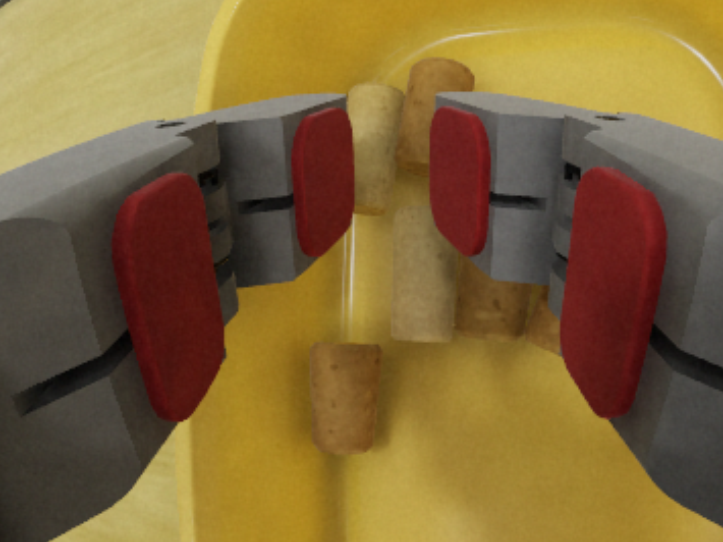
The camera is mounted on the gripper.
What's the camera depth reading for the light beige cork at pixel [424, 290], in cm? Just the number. 15.2
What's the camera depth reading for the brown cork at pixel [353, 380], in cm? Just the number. 15.3
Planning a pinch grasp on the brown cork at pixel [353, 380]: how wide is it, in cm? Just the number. 2.0
